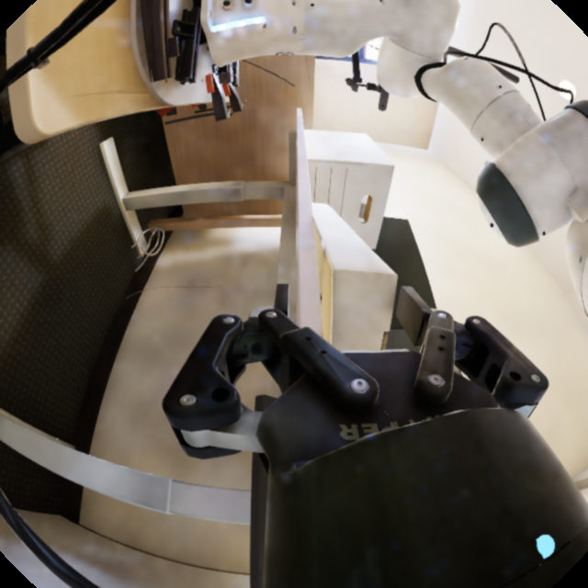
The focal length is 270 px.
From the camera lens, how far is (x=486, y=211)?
23.1 centimetres

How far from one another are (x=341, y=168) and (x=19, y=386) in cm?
123.7

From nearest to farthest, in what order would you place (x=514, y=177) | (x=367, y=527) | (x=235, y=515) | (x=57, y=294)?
(x=367, y=527), (x=514, y=177), (x=235, y=515), (x=57, y=294)

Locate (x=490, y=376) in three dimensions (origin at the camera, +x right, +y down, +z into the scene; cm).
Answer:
(9.2, 3.9, 9.9)

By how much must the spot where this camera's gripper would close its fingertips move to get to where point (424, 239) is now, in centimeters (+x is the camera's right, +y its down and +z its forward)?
(80.9, -35.2, 139.5)

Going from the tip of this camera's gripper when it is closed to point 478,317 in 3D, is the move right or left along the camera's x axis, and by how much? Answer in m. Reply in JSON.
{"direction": "right", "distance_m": 0.062}

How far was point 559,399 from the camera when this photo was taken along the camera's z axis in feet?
2.609

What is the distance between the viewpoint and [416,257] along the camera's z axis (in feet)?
3.687

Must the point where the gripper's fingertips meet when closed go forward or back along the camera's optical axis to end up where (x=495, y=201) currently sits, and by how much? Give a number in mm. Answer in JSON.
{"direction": "forward", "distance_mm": 36}

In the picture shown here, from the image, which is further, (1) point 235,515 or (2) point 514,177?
(1) point 235,515

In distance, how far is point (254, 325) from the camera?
0.399 ft

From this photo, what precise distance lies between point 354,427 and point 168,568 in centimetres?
92.7

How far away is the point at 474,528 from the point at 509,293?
1781mm

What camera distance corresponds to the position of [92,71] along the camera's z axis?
12.0cm

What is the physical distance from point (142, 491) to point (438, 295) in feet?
4.643

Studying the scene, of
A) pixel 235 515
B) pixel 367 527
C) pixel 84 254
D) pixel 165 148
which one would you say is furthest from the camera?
pixel 165 148

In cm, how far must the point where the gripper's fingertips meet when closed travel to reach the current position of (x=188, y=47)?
36.5

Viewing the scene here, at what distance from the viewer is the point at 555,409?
768 mm

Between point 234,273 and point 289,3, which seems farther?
point 234,273

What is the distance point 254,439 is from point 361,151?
85.1 cm

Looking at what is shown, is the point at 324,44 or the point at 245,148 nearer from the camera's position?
the point at 324,44

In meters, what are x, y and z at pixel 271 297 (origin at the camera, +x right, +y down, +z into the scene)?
(-0.104, 0.015, 1.241)

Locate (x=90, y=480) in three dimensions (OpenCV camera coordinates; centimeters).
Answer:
(-42.5, 38.8, 35.0)

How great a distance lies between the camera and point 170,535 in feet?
1.835

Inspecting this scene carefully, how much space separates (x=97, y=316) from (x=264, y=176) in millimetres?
1056

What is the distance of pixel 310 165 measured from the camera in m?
0.686

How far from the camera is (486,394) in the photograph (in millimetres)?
72
